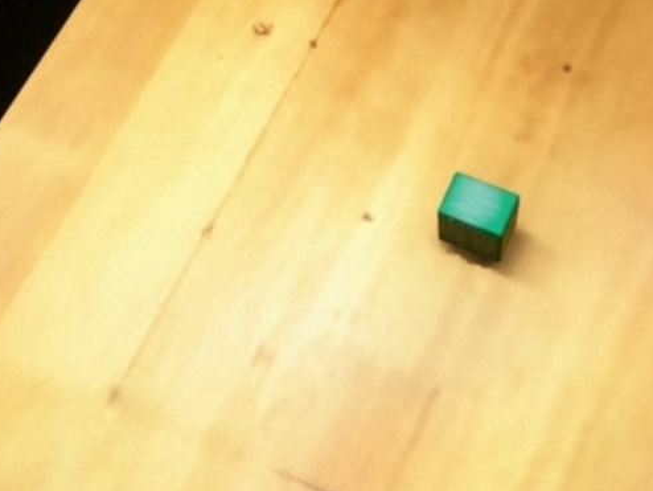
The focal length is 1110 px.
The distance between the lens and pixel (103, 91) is 651 millimetres.
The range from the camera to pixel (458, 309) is 581 millimetres.
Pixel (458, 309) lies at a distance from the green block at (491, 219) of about 55 millimetres.
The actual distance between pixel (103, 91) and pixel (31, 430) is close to 198 millimetres.
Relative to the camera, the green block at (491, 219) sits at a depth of 555 millimetres.
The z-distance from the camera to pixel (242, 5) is 663 millimetres.
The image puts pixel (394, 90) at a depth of 631 millimetres.
